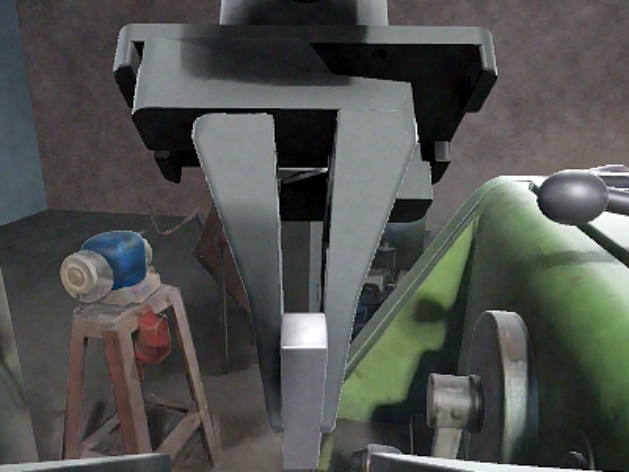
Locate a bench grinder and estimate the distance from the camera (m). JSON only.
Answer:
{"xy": [123, 284], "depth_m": 1.307}

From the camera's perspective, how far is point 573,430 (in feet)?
0.996

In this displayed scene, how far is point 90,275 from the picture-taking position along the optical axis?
4.001 ft

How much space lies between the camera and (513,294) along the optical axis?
1.533ft

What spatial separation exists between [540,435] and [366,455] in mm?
178

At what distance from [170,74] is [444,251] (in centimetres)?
62.3

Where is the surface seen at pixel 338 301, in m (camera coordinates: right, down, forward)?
(0.006, 0.016, 0.123)

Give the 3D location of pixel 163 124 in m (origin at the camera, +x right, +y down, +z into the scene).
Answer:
(-0.039, -0.029, 0.131)

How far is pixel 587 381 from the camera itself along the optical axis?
11.49 inches

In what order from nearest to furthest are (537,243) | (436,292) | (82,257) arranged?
(537,243), (436,292), (82,257)

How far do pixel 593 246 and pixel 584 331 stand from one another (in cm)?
11.7

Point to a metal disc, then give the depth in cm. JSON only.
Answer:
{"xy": [460, 411], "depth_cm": 43.4}

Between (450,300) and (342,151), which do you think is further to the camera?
(450,300)

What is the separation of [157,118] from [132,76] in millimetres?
16

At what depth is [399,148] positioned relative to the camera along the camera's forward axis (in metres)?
0.124

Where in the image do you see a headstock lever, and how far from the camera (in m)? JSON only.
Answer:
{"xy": [576, 196], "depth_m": 0.305}

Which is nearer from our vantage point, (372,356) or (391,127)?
(391,127)

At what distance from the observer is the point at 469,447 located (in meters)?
0.484

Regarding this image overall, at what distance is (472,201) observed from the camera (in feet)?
2.525

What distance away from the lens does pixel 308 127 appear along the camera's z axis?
133mm
